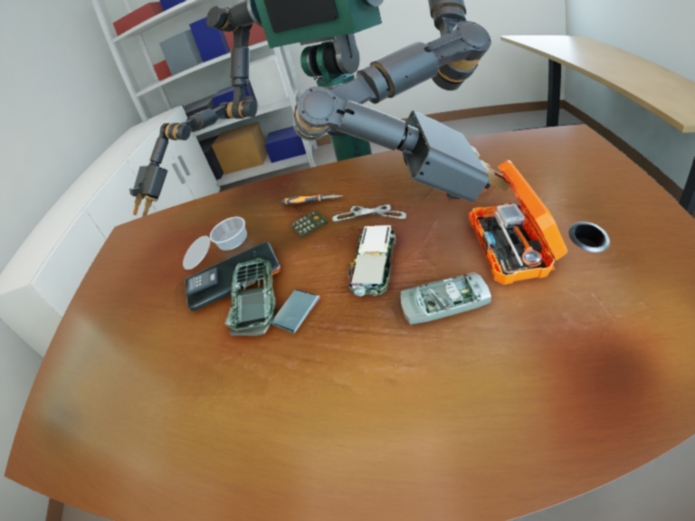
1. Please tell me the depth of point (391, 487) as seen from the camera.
Roughly 27.5 cm
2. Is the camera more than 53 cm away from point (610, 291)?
No
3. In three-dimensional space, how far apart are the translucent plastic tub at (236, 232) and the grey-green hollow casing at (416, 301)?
Roughly 37.9 cm
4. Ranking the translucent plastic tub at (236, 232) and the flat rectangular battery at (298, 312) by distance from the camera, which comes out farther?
The translucent plastic tub
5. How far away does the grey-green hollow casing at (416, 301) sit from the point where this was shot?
Roughly 41.0 cm
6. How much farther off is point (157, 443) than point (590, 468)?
Roughly 11.5 cm
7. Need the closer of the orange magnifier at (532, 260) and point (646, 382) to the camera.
Point (646, 382)
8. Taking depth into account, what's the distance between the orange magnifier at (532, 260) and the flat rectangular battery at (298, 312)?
Roughly 31.7 cm
